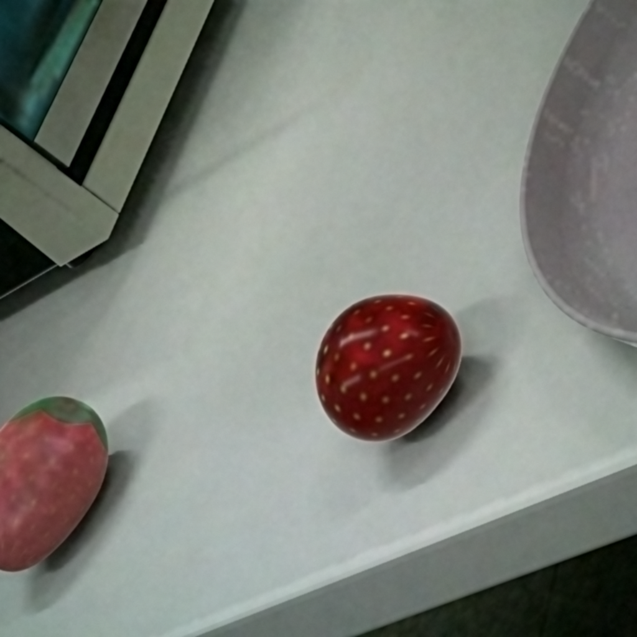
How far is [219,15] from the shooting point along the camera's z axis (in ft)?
3.474

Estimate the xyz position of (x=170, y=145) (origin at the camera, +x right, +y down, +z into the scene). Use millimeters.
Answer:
(-63, -73, 998)

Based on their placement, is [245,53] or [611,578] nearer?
[245,53]

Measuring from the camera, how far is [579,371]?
63.8 cm

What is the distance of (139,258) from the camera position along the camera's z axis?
3.087ft

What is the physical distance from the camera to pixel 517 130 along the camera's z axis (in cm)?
75.9

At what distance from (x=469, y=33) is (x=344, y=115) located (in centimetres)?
6.4

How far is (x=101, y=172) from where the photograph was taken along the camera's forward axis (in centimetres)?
94.9

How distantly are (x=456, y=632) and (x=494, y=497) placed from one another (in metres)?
1.101

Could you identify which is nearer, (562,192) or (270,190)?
(562,192)

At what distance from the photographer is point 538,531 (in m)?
0.623

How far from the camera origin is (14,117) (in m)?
0.929

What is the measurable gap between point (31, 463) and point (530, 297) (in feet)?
0.667

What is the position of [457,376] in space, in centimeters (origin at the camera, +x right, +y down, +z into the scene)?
(4.0, 1.7, 68.6)

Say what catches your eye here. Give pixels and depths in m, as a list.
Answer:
- small red fruit (394, 354): 0.659 m

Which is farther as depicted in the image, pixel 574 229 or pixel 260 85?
pixel 260 85

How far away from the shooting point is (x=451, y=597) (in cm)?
65.7

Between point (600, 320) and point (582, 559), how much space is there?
106.5cm
